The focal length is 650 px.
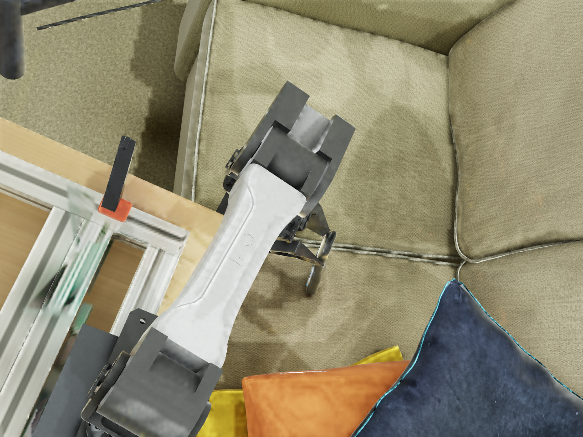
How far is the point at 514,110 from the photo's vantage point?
1245mm

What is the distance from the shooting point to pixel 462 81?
1.379m

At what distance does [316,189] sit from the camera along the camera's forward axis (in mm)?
635

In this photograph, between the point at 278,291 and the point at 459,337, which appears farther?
the point at 278,291

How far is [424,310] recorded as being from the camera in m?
1.275

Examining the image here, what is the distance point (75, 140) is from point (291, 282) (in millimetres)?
738

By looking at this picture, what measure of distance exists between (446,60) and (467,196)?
37.2cm

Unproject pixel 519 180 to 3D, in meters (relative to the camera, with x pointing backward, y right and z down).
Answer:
(-1.204, 0.425, -0.070)

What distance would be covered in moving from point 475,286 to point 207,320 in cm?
84.3

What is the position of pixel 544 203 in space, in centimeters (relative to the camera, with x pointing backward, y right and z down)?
(-117.1, 45.8, -2.8)

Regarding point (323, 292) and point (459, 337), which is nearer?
point (459, 337)

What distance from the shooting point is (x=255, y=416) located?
0.941m

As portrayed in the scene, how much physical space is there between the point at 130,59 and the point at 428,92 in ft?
2.617

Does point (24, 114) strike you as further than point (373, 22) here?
Yes

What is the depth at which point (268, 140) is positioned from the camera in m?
0.628

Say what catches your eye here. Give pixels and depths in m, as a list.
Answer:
- black remote (314, 282): 1.138 m

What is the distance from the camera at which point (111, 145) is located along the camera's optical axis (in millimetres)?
1630

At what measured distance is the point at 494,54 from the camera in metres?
1.314
